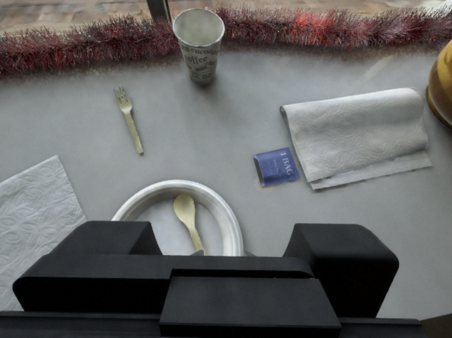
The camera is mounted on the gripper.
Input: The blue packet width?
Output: 7.8 cm
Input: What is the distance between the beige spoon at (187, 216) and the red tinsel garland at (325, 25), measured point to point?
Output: 53.1 cm
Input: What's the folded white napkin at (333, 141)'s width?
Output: 17.5 cm
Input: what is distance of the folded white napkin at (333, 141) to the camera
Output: 36.8 cm
